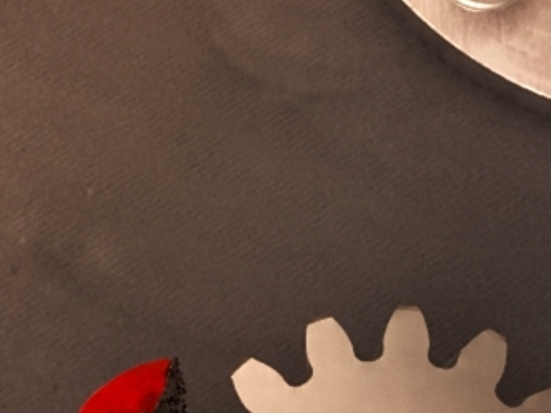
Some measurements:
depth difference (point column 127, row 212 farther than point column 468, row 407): 8 cm.
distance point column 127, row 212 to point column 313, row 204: 3 cm.
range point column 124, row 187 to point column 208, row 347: 3 cm.
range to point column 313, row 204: 17 cm.
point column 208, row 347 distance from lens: 16 cm.
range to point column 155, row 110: 17 cm.
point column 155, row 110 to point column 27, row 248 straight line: 3 cm.
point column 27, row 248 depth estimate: 16 cm.
